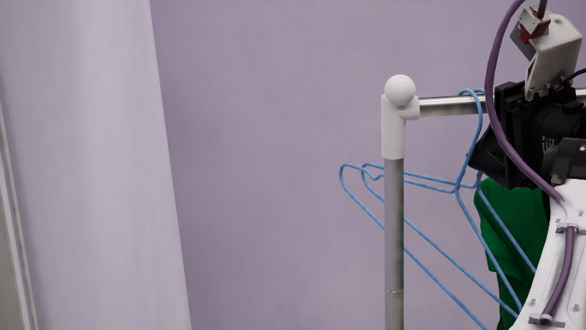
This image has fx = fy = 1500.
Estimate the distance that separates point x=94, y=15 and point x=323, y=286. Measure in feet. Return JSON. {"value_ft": 2.7}
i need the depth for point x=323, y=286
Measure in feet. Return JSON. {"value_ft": 6.3}
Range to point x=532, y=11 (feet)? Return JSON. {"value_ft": 4.4}
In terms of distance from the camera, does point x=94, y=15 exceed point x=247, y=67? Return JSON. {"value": false}
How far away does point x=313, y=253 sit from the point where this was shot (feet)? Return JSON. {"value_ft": 6.3}
